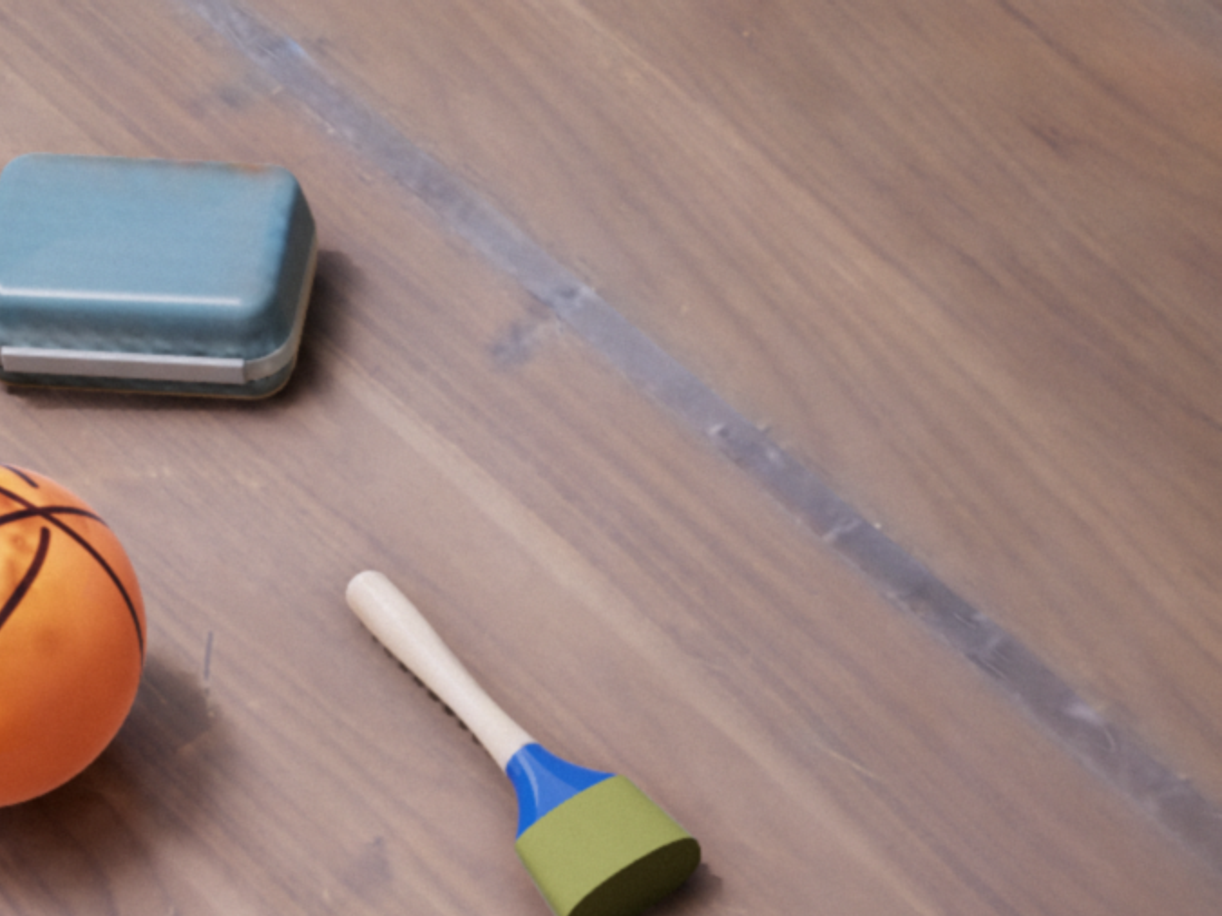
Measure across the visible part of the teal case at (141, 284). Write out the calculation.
Physical span ~ 8.5 cm
Opposite edges: (136, 392), (148, 157)
Span in the image = sqrt((148 - 136)**2 + (392 - 157)**2) = 235 px
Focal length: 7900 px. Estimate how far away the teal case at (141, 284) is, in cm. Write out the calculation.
Distance from the camera = focal length * physical span / span in the image = 7900 * 8.5 / 235 = 285.7 cm
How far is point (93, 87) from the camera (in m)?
2.895
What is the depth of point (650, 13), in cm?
288.4
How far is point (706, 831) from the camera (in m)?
2.640
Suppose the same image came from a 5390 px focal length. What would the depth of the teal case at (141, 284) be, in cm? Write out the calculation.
Distance from the camera = focal length * physical span / span in the image = 5390 * 8.5 / 235 = 195.0 cm
